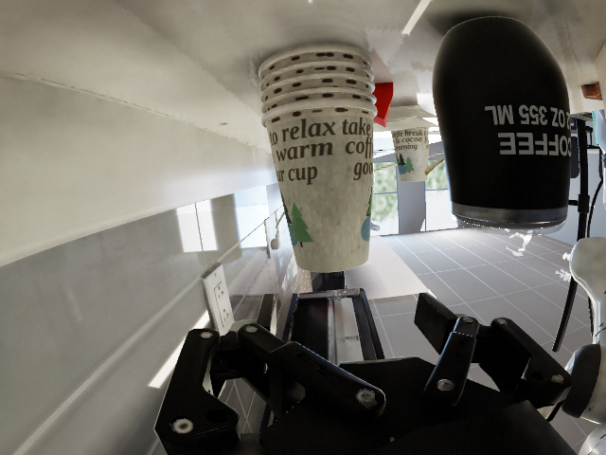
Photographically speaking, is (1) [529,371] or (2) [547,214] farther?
(2) [547,214]

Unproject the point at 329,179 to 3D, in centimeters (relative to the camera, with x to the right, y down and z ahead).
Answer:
(1.7, -3.1, 17.4)

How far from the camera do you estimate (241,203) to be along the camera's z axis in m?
0.59

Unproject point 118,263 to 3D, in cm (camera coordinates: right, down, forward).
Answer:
(-15.9, 3.1, 20.0)

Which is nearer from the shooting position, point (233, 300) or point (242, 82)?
point (242, 82)

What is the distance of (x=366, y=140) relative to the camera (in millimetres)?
180

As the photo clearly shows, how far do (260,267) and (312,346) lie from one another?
0.37 m

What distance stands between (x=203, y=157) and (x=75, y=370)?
318 millimetres

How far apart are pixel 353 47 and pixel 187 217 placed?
281 mm

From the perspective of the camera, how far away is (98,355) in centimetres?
15.5

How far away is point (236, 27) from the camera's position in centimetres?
11.9

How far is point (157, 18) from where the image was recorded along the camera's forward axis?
0.302 ft

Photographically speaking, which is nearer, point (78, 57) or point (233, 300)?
point (78, 57)

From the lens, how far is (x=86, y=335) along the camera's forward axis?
0.488 ft

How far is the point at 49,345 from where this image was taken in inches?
4.42

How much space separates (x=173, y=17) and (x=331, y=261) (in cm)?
17.7

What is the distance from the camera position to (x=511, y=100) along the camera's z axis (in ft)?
0.30
